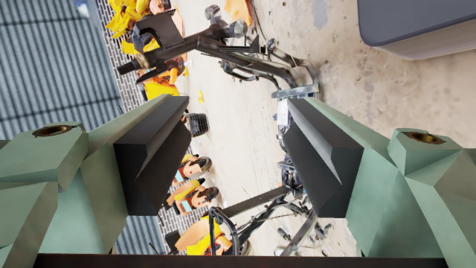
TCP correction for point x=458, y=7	Right: 24 centimeters / up: 7 centimeters
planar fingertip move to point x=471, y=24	Right: 27 centimeters / up: 5 centimeters
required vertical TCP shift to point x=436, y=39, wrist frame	Up: 4 centimeters
